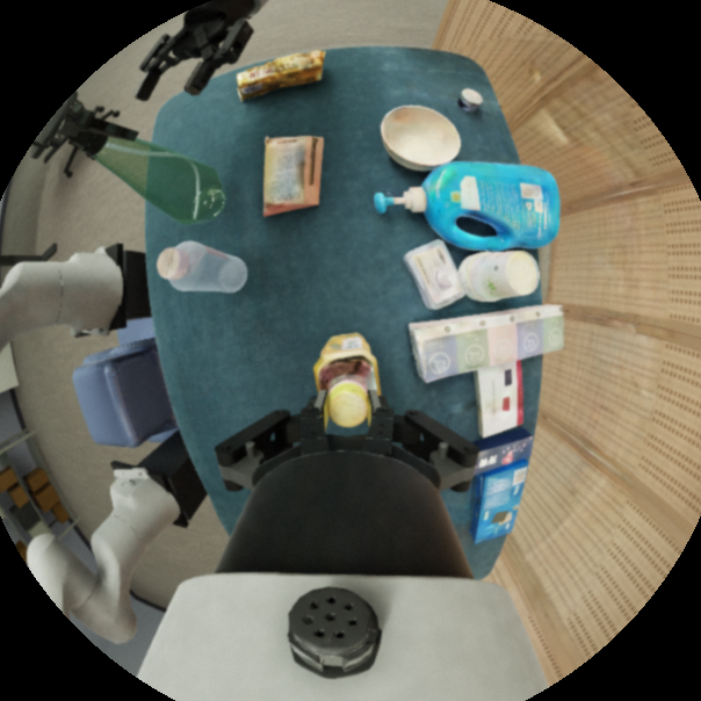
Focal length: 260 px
**How far is the blue cookie box at (498, 485) from me, looking through this camera in inches? Format: JSON**
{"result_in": 15.5}

**Distance of the blue detergent bottle at (524, 211) from the lens in inches? Format: JSON**
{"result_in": 11.2}

**Distance of the yellow tea bottle at (345, 366) relative to the clear water bottle at (230, 276) in inches? Format: JSON**
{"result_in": 8.0}

**What is the distance between the camera and the beige bowl at (423, 151) in inches? Format: JSON**
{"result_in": 13.0}

